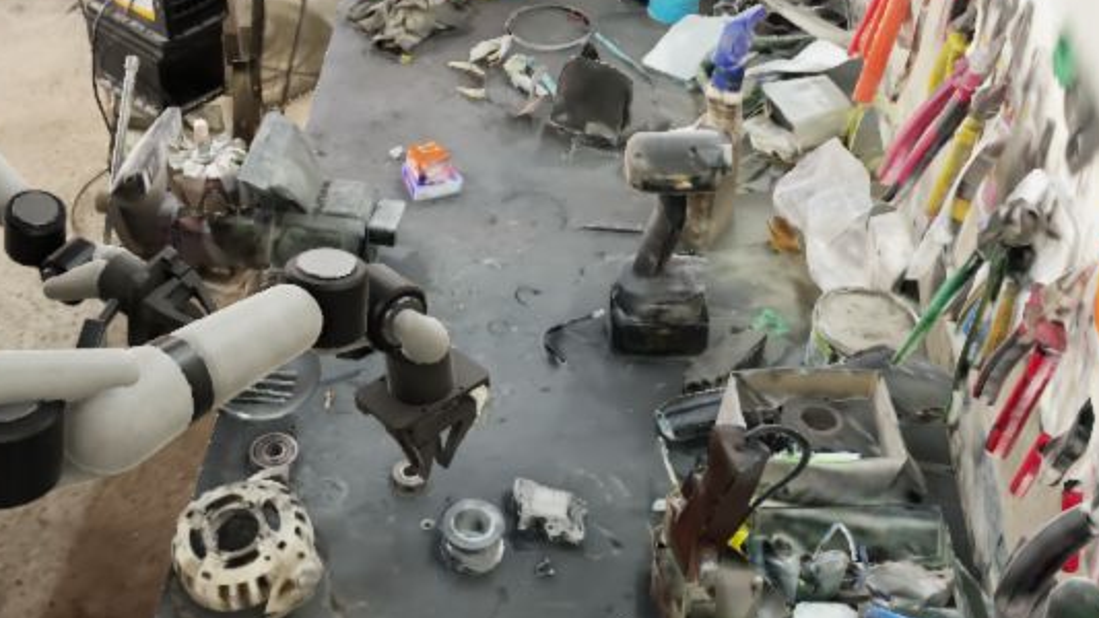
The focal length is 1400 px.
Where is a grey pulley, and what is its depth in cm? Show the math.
Location: (475, 538)
Edge pixels: (472, 499), (472, 574)
Size in the image = 574 - 499 = 75 px
Physical size ≈ 6.7 cm
Distance from the camera = focal length × physical size / size in the image = 1400 × 6.7 / 75 = 125.1 cm
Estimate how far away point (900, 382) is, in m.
1.319
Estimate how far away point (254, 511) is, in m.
1.250
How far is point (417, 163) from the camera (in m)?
1.649
